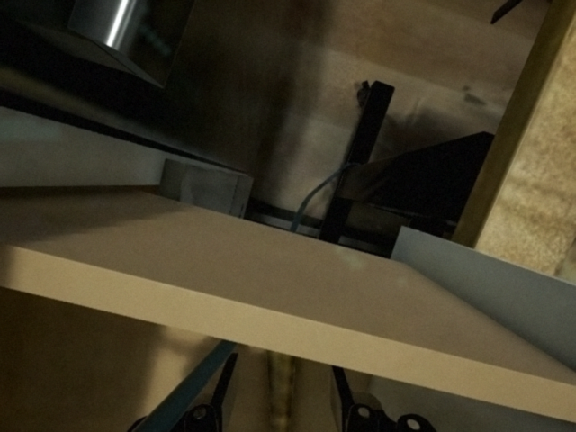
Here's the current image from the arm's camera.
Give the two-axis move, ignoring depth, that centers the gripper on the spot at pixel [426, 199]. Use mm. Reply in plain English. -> Move 165mm right and 98mm up to align with the spot at pixel [426, 199].
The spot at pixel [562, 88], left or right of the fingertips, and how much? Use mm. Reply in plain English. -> 189mm right to line up with the spot at pixel [562, 88].
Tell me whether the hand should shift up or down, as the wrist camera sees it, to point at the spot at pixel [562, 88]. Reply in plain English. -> It's up.
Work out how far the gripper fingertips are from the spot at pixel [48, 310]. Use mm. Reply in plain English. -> 182mm away.
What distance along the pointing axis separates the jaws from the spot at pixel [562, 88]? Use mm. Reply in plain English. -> Something like 31mm.
